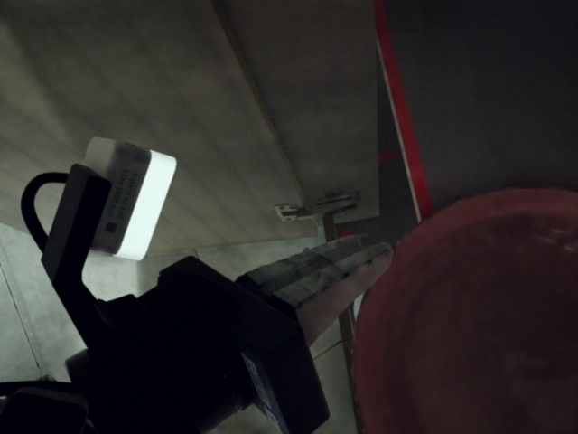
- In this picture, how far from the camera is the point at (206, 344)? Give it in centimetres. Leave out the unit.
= 19.2
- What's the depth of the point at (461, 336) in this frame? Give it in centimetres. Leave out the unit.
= 27.1
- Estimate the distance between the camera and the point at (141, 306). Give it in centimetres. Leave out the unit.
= 19.2
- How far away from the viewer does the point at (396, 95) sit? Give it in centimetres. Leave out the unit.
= 33.1
